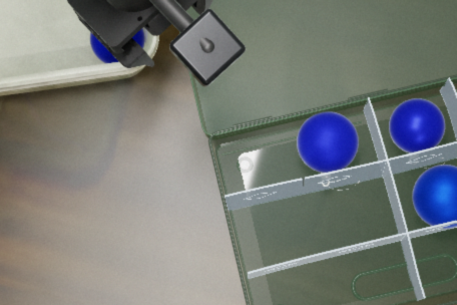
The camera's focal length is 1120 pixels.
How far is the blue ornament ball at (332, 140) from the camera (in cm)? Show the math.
True size ≈ 5.4 cm
Edge pixels: (297, 149), (357, 134)
Apparent size = √((357 - 297)² + (149 - 134)²) = 62 px
Depth = focal length · true size / apparent size = 1120 · 5.4 / 62 = 97.5 cm
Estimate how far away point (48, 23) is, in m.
1.069
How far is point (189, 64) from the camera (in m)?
0.822
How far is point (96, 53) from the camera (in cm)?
102.8
